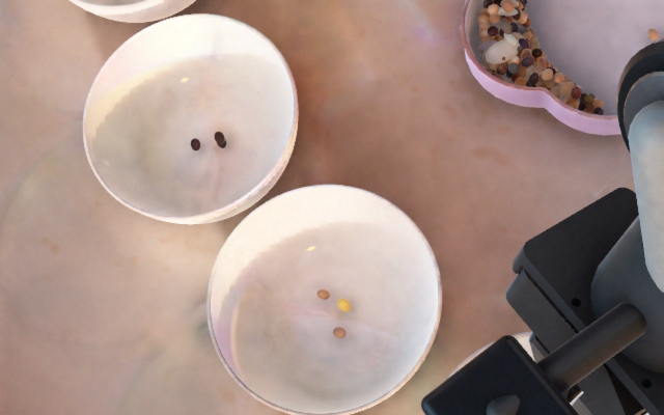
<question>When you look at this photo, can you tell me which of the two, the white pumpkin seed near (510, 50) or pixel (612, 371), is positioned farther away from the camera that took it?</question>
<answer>The white pumpkin seed near (510, 50).</answer>
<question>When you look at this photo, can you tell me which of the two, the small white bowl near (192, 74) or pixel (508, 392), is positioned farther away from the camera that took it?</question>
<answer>The small white bowl near (192, 74).</answer>
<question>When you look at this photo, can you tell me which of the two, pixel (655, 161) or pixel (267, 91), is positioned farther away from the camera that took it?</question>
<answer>Pixel (267, 91).</answer>
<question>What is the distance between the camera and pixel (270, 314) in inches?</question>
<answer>25 inches.</answer>
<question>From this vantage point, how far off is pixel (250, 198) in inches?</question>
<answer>24 inches.</answer>
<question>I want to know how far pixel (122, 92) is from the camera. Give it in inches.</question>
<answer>26 inches.</answer>
